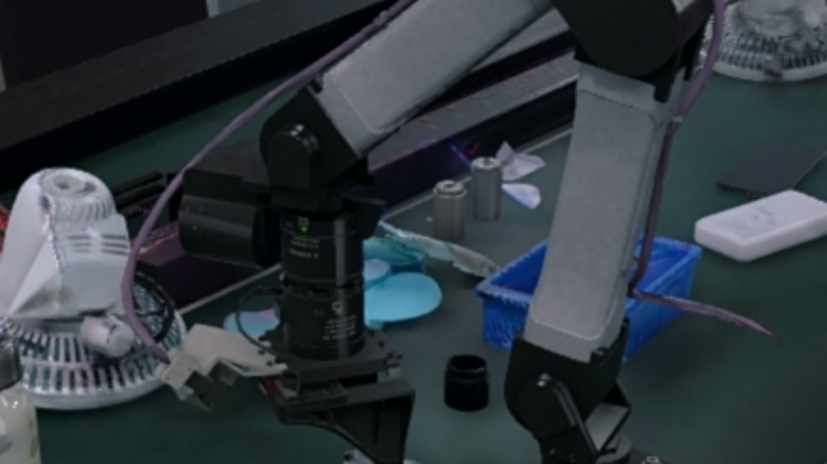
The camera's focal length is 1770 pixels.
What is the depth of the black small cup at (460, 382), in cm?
143.1
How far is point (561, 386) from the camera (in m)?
1.17
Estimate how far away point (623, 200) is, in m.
1.11
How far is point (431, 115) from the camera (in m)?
1.93
